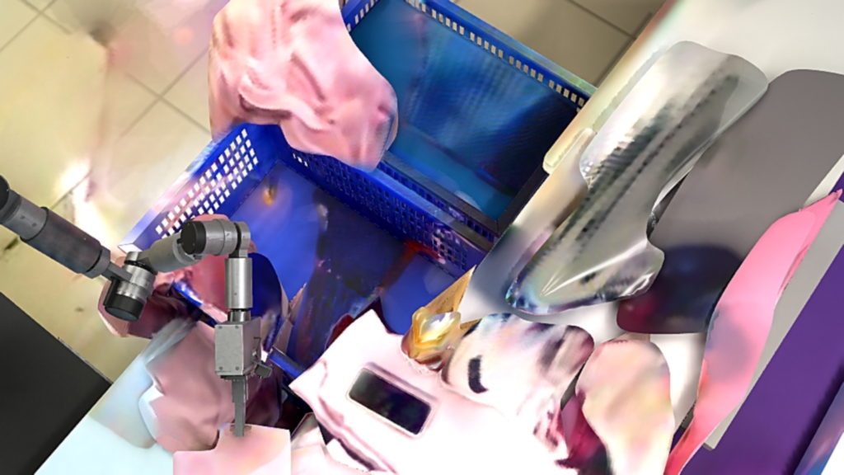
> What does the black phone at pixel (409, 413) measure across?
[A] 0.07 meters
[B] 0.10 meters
A
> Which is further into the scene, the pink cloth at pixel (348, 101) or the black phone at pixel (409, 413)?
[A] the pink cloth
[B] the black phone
A
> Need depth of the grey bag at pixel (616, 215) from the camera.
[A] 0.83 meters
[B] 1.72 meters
B
